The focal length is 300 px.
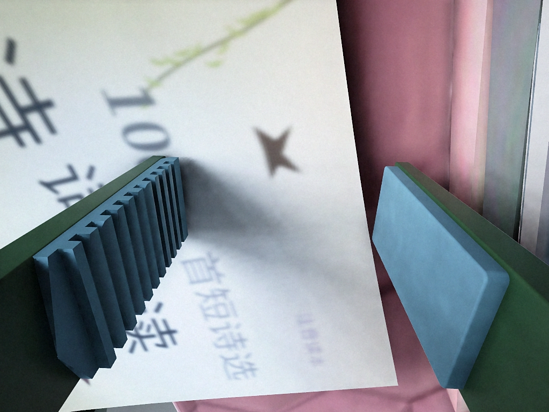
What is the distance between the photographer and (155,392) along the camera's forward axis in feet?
0.405

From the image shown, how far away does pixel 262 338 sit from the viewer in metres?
0.107

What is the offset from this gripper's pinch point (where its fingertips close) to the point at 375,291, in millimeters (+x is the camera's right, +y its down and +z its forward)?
(31, 28, 11)

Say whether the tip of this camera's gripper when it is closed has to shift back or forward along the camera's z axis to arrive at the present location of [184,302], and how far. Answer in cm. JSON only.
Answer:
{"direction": "forward", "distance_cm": 2.0}

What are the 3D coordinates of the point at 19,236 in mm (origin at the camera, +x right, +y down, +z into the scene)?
(-83, 10, 99)

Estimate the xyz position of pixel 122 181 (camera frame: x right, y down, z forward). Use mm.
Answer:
(-32, -5, 64)

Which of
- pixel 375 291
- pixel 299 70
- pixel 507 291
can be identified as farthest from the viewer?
pixel 375 291

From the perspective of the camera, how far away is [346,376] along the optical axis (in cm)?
10.9

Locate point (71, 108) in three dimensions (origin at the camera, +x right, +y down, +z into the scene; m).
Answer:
(-0.053, -0.025, 0.080)

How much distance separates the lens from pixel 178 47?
0.235ft

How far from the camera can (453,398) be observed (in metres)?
0.131

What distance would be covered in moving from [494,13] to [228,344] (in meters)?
0.119

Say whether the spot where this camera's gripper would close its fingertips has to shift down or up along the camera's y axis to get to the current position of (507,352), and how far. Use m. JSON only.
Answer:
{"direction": "down", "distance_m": 0.020}

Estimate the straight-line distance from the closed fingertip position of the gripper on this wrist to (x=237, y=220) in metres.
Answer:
0.015

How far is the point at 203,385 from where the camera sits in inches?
4.68

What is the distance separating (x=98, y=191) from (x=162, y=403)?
155.5 cm

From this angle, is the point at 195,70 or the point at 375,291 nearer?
the point at 195,70

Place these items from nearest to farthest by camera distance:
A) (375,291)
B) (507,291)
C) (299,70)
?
(507,291) → (299,70) → (375,291)

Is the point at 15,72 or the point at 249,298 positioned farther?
the point at 249,298

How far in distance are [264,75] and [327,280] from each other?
63mm

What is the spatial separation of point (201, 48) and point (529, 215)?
0.083 metres

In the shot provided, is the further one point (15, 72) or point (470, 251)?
point (15, 72)

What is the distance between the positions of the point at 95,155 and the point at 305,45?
64 millimetres

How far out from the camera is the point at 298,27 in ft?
0.225

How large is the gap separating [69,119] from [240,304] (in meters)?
0.074

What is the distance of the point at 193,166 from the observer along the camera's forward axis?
85mm

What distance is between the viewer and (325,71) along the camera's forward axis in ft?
0.238
